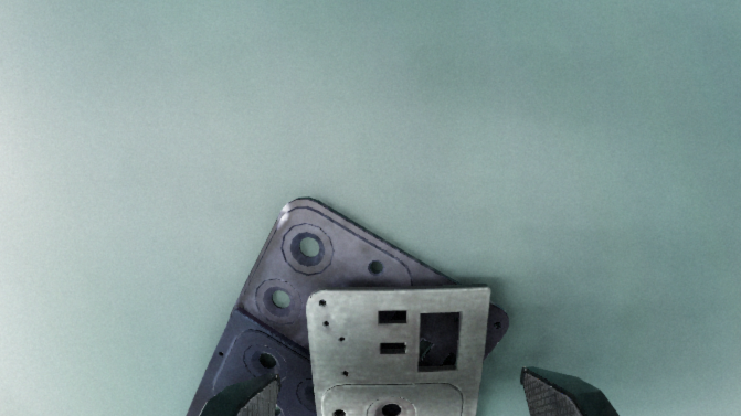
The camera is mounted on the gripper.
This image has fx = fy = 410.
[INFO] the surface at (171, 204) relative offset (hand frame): Left: 7.5 cm / up: 3.7 cm / forward: 3.0 cm
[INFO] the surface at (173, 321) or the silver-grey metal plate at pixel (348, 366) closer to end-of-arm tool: The silver-grey metal plate at pixel (348, 366)
